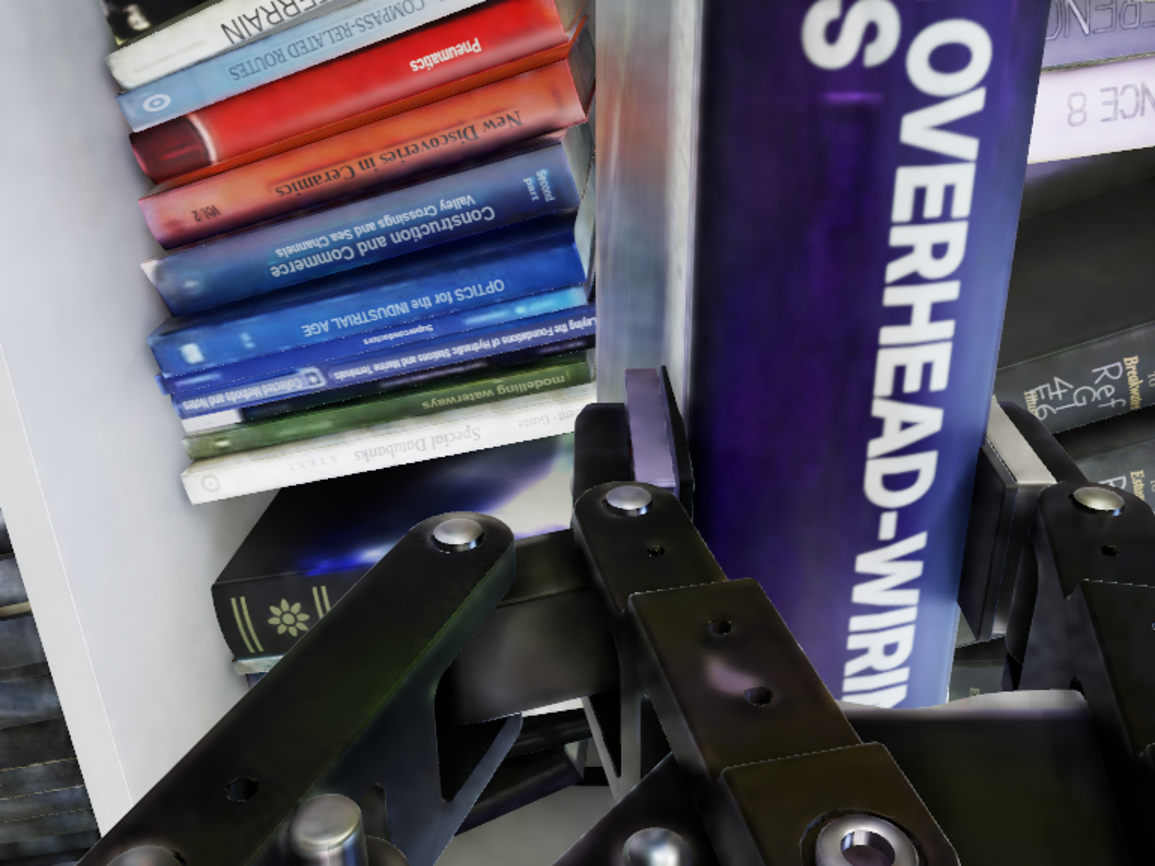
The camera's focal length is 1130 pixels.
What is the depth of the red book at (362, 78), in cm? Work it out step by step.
Real size ≈ 2.9 cm
Endpoints: (353, 51), (374, 111)
Apparent size = √((374 − 353)² + (111 − 51)²) = 64 px
Depth = focal length × real size ÷ apparent size = 1130 × 2.9 ÷ 64 = 51.2 cm
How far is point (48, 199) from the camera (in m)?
0.502
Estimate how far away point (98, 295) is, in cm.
54.2
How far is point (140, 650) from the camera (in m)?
0.575
